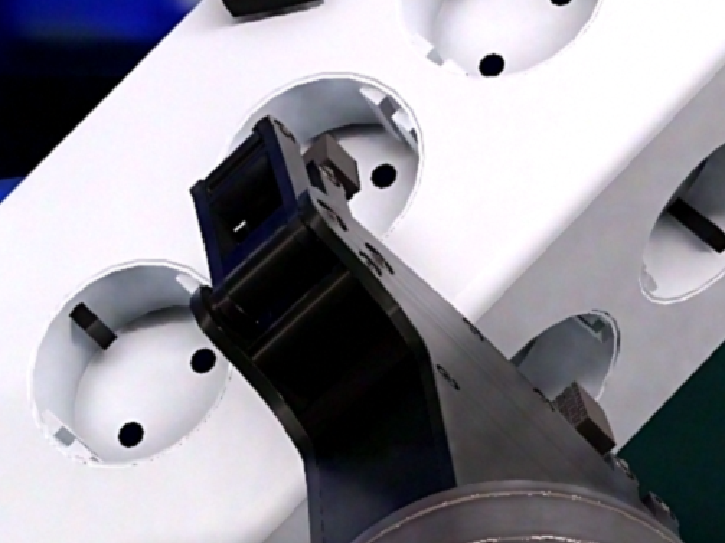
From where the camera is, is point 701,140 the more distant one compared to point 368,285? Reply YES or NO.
YES
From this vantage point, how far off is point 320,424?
38.9 cm
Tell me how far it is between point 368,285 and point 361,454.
3.0 cm
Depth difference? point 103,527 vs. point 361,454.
10.6 cm
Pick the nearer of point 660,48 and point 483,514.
point 483,514
